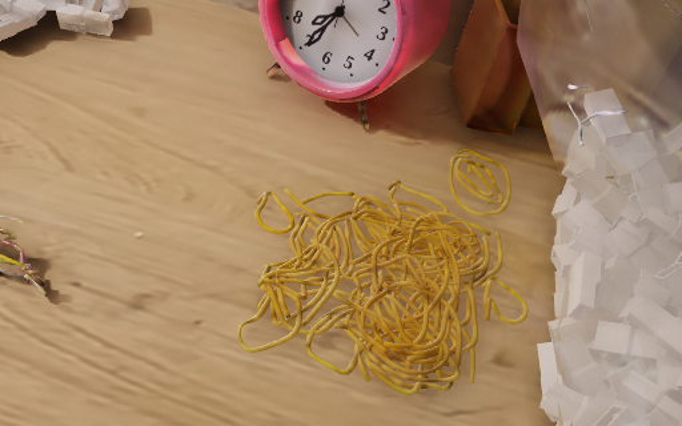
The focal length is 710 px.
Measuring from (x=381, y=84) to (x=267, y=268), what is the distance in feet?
0.370

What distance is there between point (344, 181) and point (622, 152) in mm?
131

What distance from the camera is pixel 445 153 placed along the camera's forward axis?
0.382 m

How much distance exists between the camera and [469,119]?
397 mm

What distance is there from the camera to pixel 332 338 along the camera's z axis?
11.34 inches

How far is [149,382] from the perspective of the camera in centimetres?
26.1

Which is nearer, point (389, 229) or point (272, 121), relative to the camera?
point (389, 229)

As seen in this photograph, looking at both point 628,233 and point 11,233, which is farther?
point 628,233

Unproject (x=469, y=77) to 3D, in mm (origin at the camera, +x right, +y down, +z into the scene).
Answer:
(72, -76, 400)

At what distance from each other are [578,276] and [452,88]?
166 millimetres

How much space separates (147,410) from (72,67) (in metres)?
0.206

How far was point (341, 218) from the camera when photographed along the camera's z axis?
0.327 metres

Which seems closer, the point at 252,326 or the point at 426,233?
the point at 252,326

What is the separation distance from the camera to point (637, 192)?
31.4 cm

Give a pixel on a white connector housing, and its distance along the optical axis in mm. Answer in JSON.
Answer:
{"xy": [83, 15], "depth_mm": 389}

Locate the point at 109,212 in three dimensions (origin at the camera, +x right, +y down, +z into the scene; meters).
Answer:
(-0.102, 0.000, 0.313)

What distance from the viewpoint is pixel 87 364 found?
0.858 feet

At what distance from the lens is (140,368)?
26.4cm
